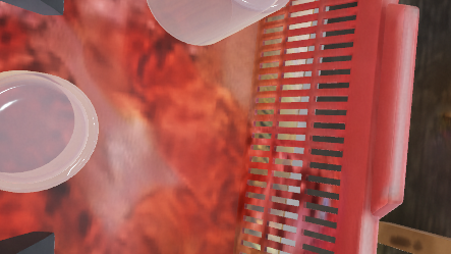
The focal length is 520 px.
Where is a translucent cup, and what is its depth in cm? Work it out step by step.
Position in the image: (41, 137)
Opposite edges: (37, 72), (37, 191)
Apparent size = 191 - 72 = 119 px
Physical size: about 4.9 cm
Distance = focal length * physical size / apparent size = 520 * 4.9 / 119 = 21.4 cm
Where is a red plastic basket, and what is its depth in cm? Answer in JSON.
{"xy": [154, 104], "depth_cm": 33.0}
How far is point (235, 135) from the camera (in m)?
0.355
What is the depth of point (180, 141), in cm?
33.8
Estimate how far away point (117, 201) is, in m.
0.319
